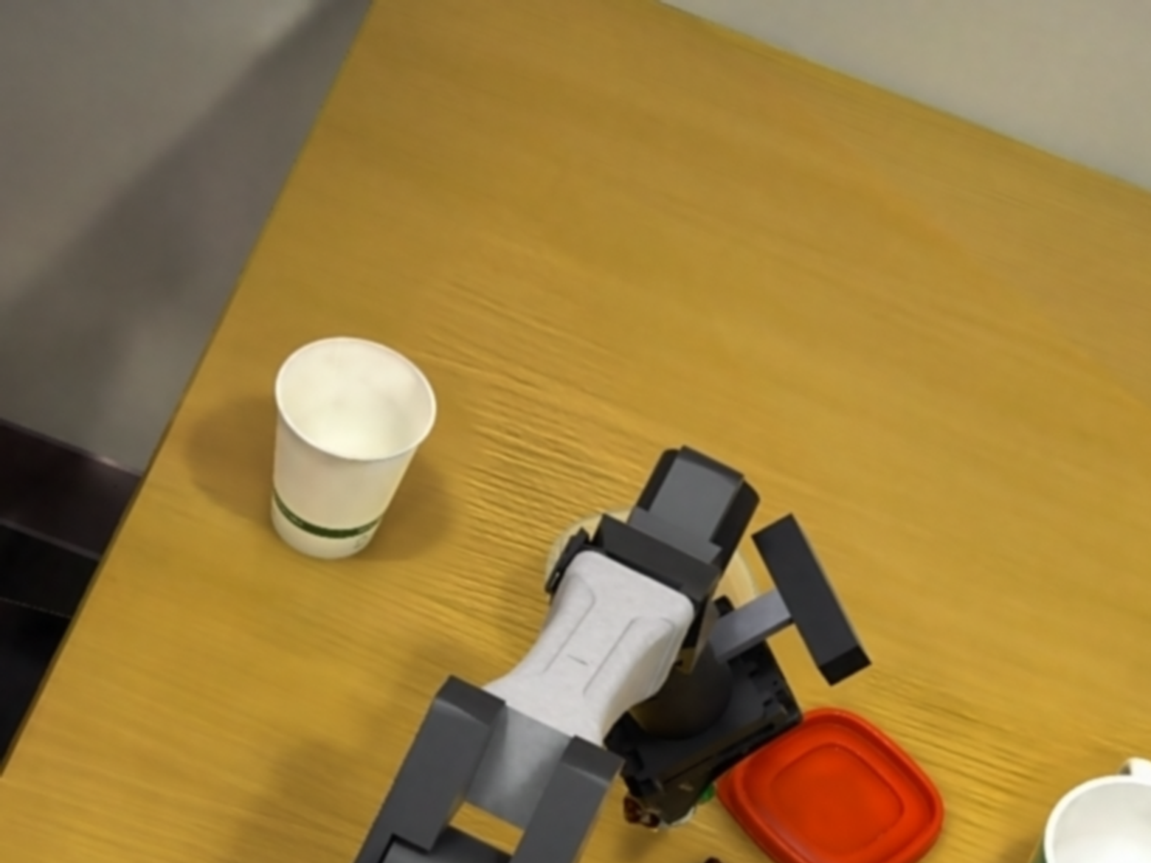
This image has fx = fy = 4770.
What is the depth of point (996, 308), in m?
3.02
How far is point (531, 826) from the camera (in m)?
2.17
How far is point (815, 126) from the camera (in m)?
3.08
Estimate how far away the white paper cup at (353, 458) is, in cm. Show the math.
Real size ≈ 12.6 cm
Edge pixels: (351, 554), (356, 338)
Size in the image = √((356 - 351)² + (554 - 338)²) = 216 px
Depth = focal length × real size / size in the image = 4770 × 12.6 / 216 = 278.2 cm
